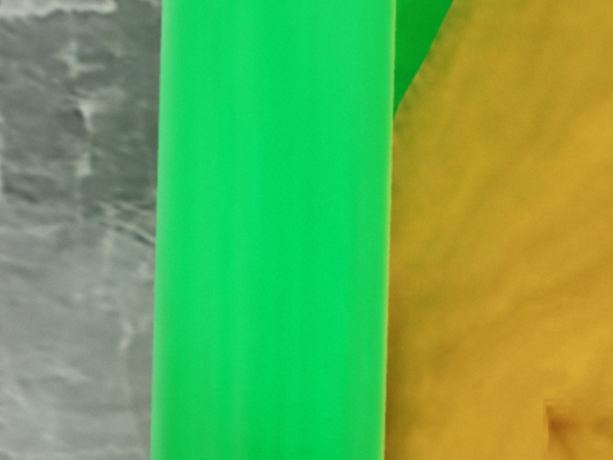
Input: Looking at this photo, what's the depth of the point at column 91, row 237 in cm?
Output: 18.6
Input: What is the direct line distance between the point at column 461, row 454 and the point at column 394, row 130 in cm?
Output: 4.6
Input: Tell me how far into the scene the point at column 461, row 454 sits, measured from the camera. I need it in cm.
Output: 9.6
